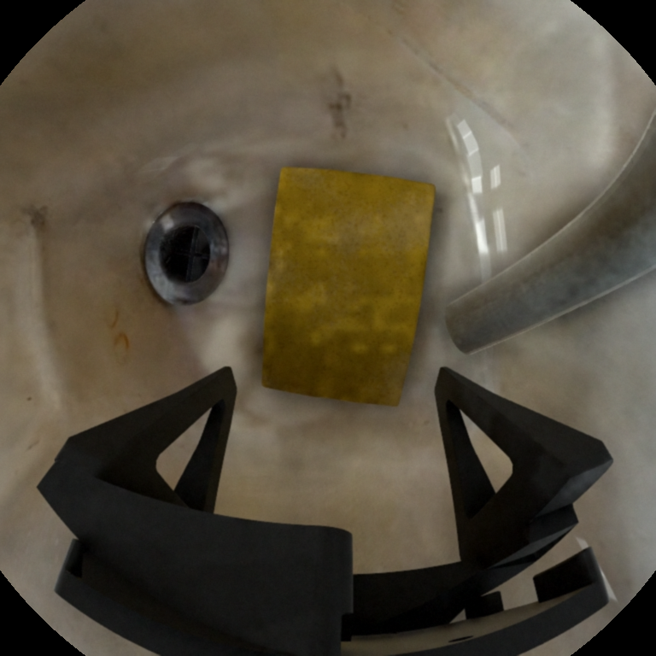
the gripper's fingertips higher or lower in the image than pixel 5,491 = higher
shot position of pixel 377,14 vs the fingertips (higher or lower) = higher
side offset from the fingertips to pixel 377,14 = 1.5 centimetres right
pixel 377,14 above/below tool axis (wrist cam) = 15.0 centimetres up
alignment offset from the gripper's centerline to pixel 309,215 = 1.2 centimetres left, 6.1 centimetres up
